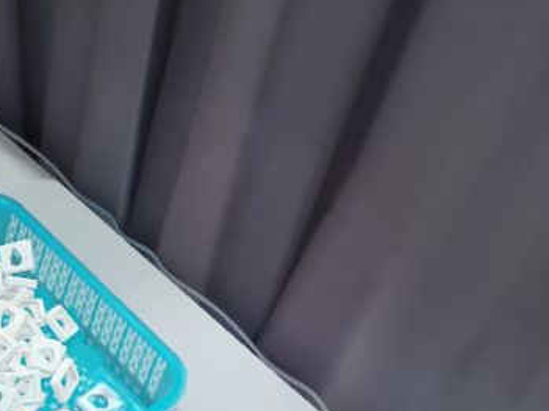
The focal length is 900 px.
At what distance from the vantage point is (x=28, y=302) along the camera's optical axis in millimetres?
801

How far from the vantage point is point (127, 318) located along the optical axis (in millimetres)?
765

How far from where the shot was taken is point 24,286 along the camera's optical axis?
2.617 feet

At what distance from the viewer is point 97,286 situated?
2.557ft

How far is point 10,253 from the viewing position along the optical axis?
81.7cm

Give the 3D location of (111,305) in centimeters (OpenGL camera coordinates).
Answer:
(-14.2, -8.7, -77.3)

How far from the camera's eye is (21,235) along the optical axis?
82.7 centimetres

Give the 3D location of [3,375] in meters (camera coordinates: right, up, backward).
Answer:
(-0.225, -0.142, -0.729)

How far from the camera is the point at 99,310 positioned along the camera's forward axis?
785mm

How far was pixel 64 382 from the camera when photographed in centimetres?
77.6

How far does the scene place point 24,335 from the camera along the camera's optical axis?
2.569ft
